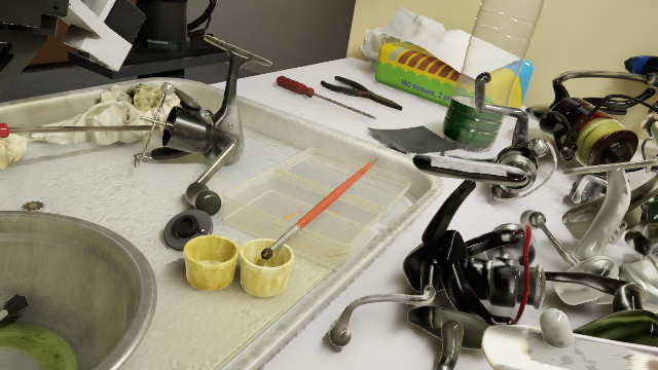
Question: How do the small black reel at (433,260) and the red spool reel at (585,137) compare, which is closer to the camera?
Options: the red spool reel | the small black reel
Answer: the small black reel

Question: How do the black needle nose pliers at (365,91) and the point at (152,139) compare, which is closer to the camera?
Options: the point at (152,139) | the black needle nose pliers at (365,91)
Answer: the point at (152,139)

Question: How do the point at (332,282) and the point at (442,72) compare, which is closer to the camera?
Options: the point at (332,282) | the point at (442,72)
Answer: the point at (332,282)

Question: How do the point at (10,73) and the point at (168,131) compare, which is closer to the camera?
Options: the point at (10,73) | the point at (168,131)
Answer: the point at (10,73)

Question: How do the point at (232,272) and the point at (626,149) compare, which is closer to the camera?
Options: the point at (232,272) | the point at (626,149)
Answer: the point at (232,272)

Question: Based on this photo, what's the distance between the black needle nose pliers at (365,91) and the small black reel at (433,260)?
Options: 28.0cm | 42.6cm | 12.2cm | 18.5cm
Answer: 42.6cm

